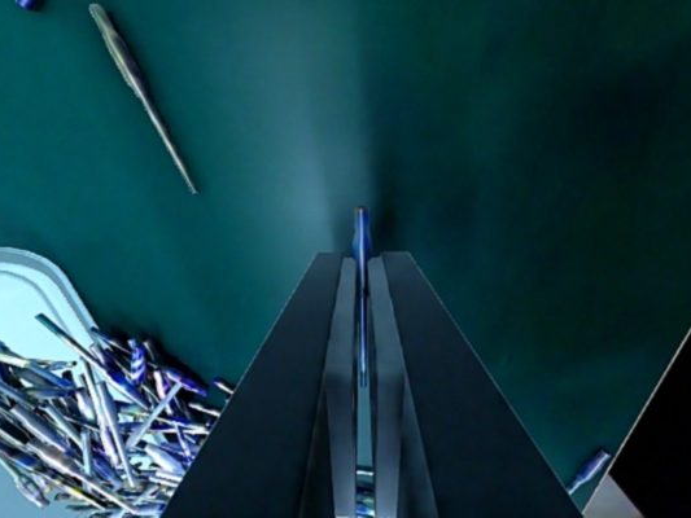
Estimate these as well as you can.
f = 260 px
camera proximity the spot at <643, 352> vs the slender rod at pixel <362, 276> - The slender rod at pixel <362, 276>.
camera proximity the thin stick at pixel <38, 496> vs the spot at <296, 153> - The spot at <296, 153>.
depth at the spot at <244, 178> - 0.086 m.
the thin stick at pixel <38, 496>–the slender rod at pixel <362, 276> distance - 0.189 m.
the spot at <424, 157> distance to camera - 0.082 m.
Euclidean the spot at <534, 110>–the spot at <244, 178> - 0.091 m.
